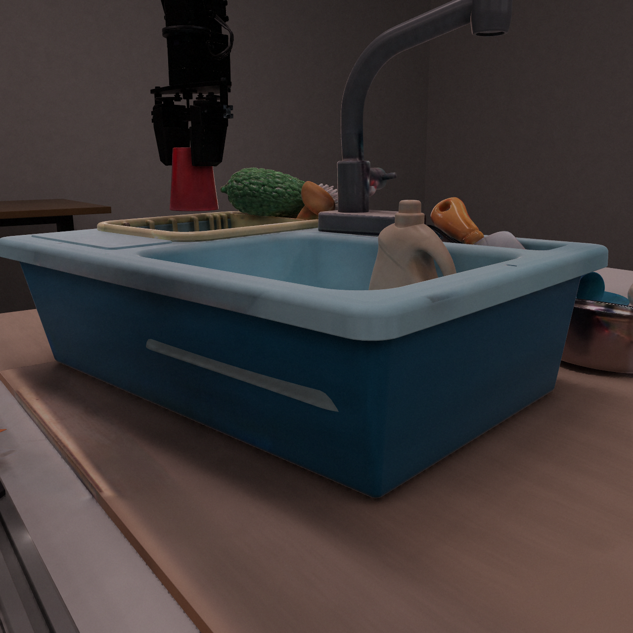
Q1. what depth is the toy sink @ (277, 323) at
(1) 1.922 m
(2) 0.324 m
(3) 1.061 m
(4) 0.586 m
A1. (2) 0.324 m

Q2. For this image, determine the depth of the green bitter melon @ (279, 197).
(1) 1.040 m
(2) 0.605 m
(3) 0.204 m
(4) 0.352 m
A2. (2) 0.605 m

Q3. how far is the beige drying rack @ (241, 226) from the green bitter melon @ (279, 197) in real life
(1) 0.284 m
(2) 0.139 m
(3) 0.580 m
(4) 0.068 m
A3. (4) 0.068 m

